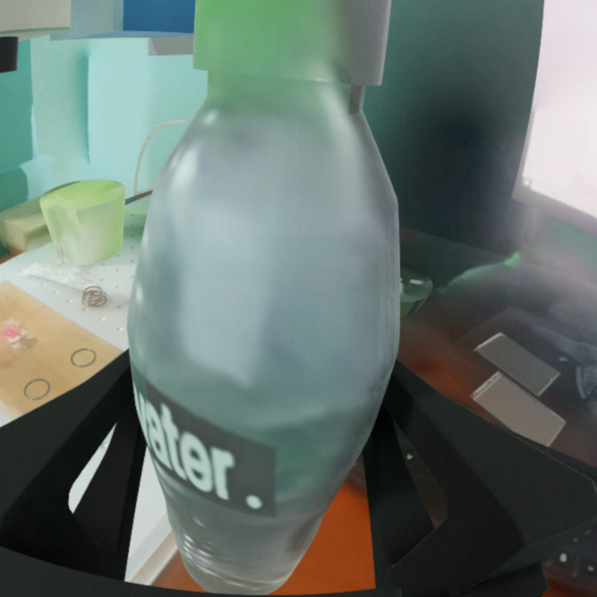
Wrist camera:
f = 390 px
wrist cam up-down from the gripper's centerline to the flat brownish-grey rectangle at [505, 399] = 0.18 meters down
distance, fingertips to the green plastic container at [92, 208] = 0.34 meters
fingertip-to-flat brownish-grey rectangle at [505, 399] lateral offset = 0.23 meters right
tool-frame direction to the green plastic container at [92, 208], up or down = down
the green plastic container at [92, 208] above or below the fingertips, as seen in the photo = above
